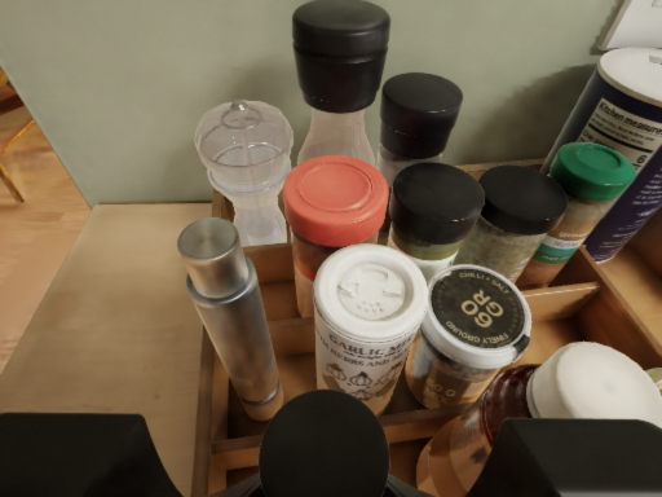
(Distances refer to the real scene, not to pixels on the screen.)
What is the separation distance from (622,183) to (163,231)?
13.54 inches

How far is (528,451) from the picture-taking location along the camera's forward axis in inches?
1.62

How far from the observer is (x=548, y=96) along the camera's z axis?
0.31 meters

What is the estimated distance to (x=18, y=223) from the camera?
1608 mm

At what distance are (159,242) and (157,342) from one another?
0.10 m

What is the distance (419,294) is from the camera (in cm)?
16.0

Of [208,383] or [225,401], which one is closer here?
[208,383]

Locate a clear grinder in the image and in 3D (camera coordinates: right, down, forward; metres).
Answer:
[256, 143], at (-0.044, -0.063, 0.222)

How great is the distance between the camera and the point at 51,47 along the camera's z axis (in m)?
0.26

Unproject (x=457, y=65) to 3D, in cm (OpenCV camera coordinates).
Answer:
(9.6, -13.9, 28.5)

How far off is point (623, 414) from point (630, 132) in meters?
0.21

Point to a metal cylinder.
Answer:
(225, 299)

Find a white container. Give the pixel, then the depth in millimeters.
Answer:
[357,335], 149 millimeters

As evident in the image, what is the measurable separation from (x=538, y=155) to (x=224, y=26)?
0.29m

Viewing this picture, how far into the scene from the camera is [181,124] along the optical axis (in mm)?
314

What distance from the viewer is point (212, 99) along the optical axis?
0.977 ft

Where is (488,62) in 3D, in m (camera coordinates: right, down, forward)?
(0.119, -0.141, 0.284)

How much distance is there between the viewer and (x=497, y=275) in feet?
0.65

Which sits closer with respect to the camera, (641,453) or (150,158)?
(641,453)

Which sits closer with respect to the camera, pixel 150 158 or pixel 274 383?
pixel 274 383
